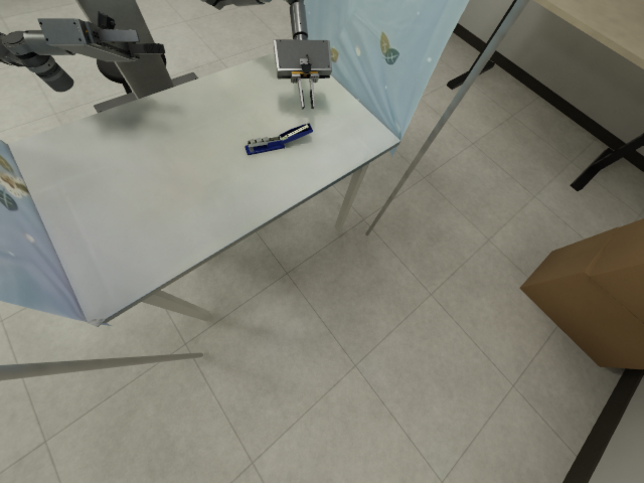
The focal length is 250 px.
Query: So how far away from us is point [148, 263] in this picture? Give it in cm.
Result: 62.2 cm
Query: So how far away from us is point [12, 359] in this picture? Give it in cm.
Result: 111.3 cm
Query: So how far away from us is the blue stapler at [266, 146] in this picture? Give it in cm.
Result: 79.7 cm
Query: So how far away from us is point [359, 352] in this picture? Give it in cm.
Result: 128.7 cm
